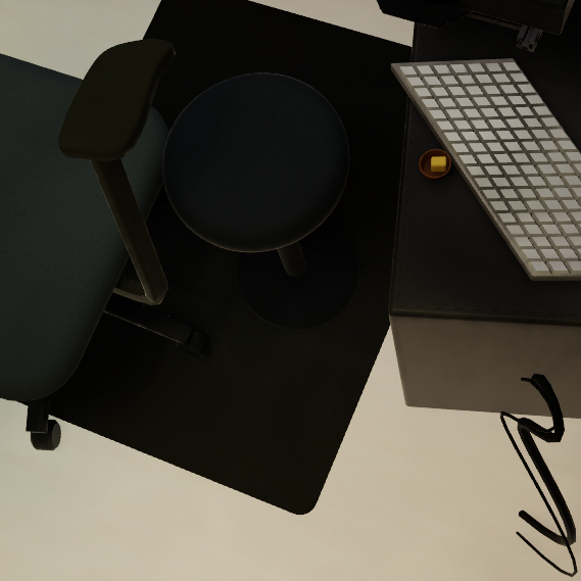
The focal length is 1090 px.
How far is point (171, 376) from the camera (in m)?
1.960
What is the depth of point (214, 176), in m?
1.524
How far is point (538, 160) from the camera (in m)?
1.389
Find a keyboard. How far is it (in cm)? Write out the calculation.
Position in the image: (578, 240)
Endpoints: (481, 204), (571, 140)
Size in pixels = √((571 − 481)² + (204 − 140)²) = 110 px
Real size ≈ 14.0 cm
Depth = focal length × real size / size in pixels = 1090 × 14.0 / 110 = 138.7 cm
